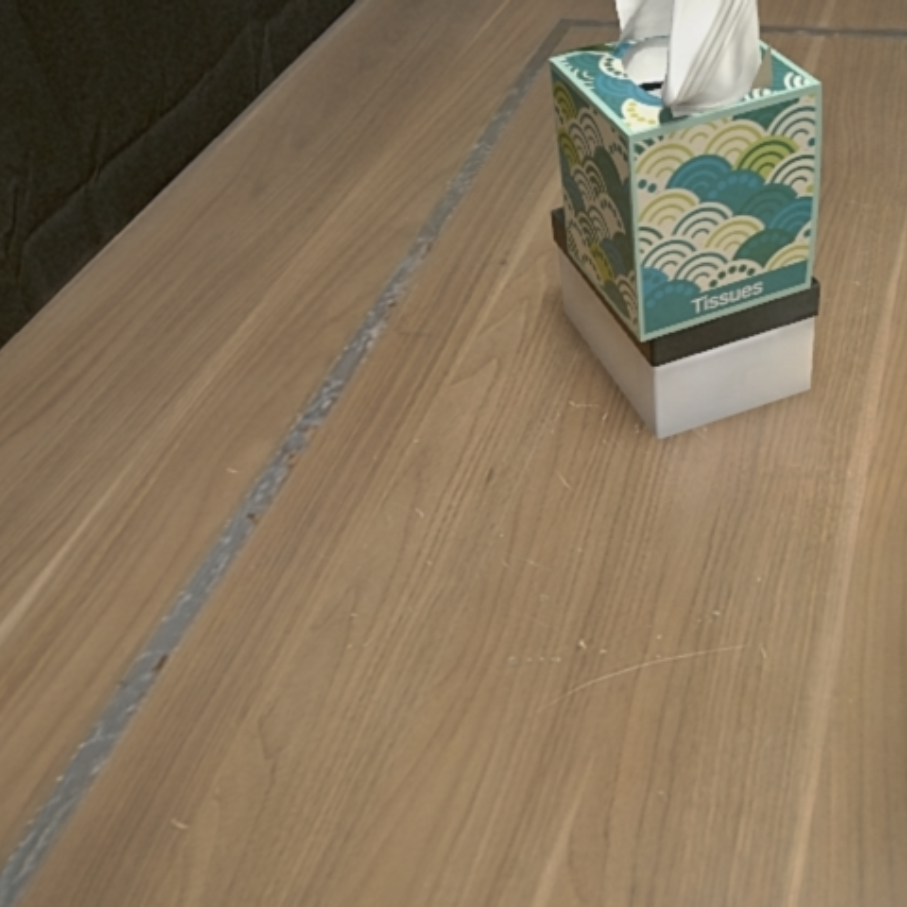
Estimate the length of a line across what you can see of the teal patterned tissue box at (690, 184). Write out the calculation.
Physical size ~ 15.6 cm
Edge pixels: (563, 197), (820, 172)
Size in the image = sqrt((820 - 563)**2 + (197 - 172)**2) = 258 px
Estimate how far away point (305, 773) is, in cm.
59.7
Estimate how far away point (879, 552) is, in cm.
67.7
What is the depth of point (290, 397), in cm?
82.2
